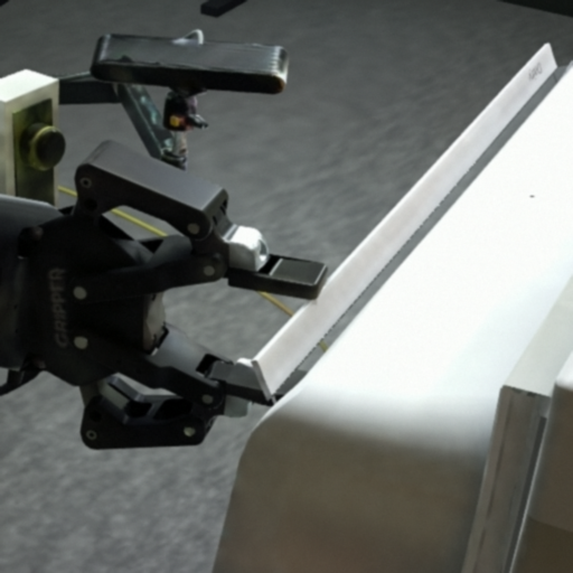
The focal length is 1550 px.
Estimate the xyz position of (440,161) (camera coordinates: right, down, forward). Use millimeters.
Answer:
(74, -60, 749)

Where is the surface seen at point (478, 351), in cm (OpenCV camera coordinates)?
(7.1, 2.4, 57.1)

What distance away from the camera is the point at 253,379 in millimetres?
658

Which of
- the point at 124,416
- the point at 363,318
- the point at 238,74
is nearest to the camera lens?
the point at 363,318

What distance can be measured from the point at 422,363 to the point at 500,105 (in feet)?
0.96

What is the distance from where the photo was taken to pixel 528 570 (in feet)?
1.65

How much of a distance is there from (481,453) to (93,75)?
903mm

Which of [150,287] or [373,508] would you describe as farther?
[150,287]

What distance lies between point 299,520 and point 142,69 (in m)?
0.83

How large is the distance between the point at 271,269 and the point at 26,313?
0.11 m

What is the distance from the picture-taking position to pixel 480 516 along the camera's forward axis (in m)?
0.52

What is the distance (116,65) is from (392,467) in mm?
864

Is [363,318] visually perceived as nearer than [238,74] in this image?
Yes

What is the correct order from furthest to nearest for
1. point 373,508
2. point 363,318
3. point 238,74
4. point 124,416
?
point 238,74
point 124,416
point 363,318
point 373,508

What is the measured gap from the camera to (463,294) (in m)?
0.62

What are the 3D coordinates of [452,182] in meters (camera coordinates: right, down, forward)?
(0.081, -0.050, 0.756)

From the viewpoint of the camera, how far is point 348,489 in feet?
1.82

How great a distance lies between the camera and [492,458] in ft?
1.68

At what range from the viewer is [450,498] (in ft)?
1.75

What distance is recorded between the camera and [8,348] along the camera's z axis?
64.9cm

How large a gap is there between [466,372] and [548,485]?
82mm

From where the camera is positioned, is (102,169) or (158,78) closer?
(102,169)

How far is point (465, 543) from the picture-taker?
21.28 inches
